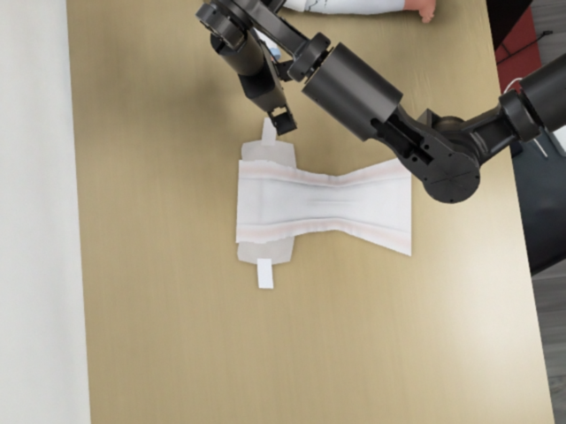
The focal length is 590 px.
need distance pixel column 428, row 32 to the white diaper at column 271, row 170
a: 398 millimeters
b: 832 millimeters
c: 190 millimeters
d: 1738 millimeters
a
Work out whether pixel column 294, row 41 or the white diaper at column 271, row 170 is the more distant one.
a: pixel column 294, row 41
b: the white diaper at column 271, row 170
b
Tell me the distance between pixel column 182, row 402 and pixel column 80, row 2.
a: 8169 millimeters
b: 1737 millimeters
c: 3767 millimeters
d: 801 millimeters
d
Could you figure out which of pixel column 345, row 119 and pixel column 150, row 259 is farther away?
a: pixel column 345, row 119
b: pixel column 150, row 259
b
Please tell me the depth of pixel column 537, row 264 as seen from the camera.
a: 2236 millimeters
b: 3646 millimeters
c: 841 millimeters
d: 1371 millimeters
d
